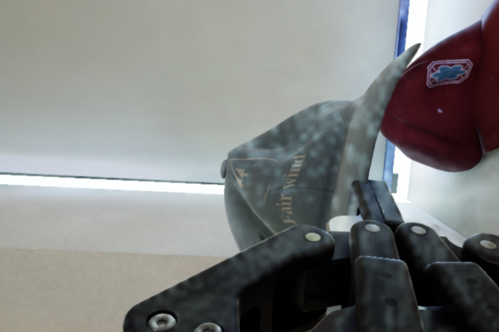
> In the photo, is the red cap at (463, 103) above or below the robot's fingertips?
Above
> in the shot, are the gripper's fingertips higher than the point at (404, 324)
Yes
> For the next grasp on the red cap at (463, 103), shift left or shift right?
Right
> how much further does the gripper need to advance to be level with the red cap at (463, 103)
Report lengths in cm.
Approx. 40.1 centimetres
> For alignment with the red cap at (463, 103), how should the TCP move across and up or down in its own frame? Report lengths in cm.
Right: 19.0 centimetres; down: 5.0 centimetres
